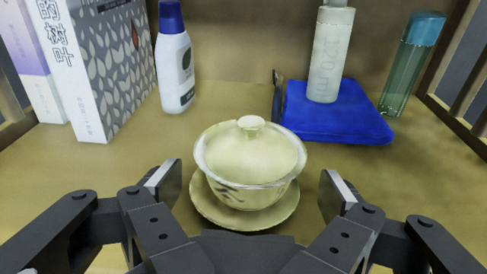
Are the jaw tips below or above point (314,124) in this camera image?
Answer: below
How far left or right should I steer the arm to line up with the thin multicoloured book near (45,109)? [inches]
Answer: left 9.9
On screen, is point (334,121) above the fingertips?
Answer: yes
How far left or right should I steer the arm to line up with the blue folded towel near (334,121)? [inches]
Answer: right 3.9
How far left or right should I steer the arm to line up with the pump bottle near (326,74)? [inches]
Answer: right 3.9
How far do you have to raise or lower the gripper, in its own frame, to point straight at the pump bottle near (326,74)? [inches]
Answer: up 1.7
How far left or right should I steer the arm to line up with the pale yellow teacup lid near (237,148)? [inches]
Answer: left 0.4
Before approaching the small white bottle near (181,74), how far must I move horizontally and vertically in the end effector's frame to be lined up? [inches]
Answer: left 3.6, then up 1.8
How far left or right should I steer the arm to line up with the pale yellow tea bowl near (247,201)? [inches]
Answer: left 0.1
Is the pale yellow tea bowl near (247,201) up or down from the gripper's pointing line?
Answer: down
